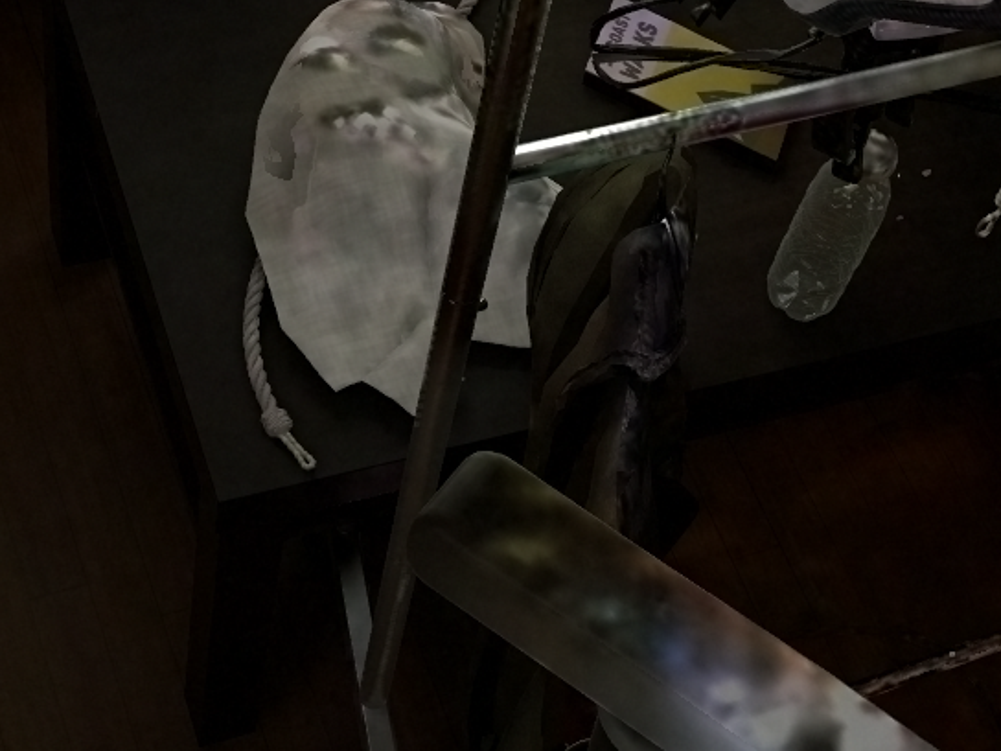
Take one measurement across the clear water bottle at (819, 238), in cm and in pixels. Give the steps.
Actual size ≈ 5.9 cm
Edge pixels: (791, 224), (861, 259)
Size in pixels = sqrt((861 - 791)^2 + (259 - 224)^2) = 78 px
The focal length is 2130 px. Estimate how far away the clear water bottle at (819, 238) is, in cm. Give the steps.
Depth = focal length * actual size / size in pixels = 2130 * 5.9 / 78 = 161.1 cm
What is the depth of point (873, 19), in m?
1.224
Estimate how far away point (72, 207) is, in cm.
202.4
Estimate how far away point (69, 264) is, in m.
2.100
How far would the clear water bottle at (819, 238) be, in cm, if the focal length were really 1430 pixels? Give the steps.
Depth = focal length * actual size / size in pixels = 1430 * 5.9 / 78 = 108.2 cm
